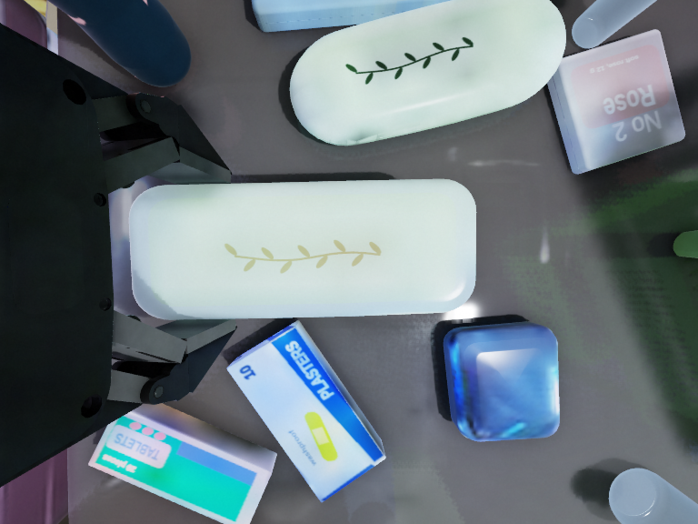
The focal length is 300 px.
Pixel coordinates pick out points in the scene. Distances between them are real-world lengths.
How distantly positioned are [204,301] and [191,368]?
0.099 feet

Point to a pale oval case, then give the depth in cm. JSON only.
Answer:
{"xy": [507, 49], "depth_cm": 16.2}

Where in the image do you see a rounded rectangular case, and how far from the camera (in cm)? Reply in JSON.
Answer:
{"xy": [256, 226], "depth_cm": 13.5}

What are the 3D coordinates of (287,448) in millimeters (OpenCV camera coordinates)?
(-37, 112, 178)

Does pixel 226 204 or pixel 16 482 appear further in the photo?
pixel 16 482

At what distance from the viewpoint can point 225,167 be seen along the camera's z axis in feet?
0.477

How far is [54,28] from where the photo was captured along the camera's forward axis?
731 millimetres

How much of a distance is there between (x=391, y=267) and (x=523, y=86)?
5.17 inches

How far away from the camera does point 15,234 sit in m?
0.053

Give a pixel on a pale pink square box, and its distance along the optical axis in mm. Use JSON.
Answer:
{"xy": [633, 110], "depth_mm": 183}

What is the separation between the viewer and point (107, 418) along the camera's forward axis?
0.292ft

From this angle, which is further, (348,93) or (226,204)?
(348,93)

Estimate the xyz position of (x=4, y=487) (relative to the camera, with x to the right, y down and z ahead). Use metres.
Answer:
(-0.249, 0.163, 0.215)

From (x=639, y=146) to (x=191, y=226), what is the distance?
0.262 metres

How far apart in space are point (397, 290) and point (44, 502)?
0.348 metres

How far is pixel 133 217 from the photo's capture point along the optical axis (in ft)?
0.437

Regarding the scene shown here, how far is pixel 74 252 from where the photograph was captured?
0.063 m

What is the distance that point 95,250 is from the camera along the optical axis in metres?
0.067

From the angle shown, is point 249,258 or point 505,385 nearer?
point 249,258

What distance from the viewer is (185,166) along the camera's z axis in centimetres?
11.8

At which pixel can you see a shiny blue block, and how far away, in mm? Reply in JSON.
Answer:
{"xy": [492, 387], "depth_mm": 175}
